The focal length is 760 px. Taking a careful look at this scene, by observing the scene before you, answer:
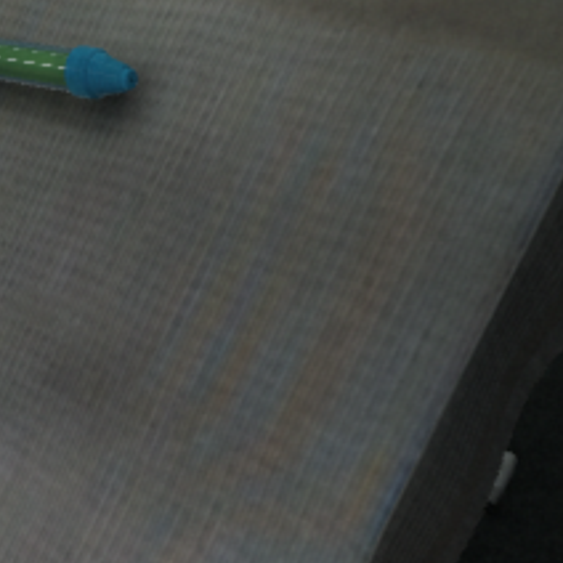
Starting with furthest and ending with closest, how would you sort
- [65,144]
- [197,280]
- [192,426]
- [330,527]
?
[65,144] → [197,280] → [192,426] → [330,527]

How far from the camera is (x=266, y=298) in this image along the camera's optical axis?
0.424 meters

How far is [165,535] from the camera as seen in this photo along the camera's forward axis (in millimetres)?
391

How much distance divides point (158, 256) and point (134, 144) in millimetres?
83

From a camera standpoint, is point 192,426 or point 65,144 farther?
point 65,144

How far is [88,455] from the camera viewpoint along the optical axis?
42.7 centimetres

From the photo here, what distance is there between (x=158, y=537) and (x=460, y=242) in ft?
0.701

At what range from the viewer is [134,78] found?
49.7cm

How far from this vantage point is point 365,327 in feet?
1.305

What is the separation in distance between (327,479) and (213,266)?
5.55 inches

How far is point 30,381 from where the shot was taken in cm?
46.3

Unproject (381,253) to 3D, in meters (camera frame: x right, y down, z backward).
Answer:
(0.049, -0.012, -0.410)

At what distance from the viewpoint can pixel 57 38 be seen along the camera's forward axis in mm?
565

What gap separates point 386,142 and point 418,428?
155mm

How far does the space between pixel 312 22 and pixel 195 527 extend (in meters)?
0.294

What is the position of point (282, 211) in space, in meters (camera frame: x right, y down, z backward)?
(-0.001, -0.037, -0.442)

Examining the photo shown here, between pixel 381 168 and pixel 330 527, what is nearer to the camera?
pixel 330 527

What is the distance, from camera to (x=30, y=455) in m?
0.442

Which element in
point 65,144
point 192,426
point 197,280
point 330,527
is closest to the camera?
point 330,527

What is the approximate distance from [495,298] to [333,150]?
124mm

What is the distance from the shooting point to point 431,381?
1.232ft

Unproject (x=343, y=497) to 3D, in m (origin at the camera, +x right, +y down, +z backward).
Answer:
(0.031, 0.105, -0.367)
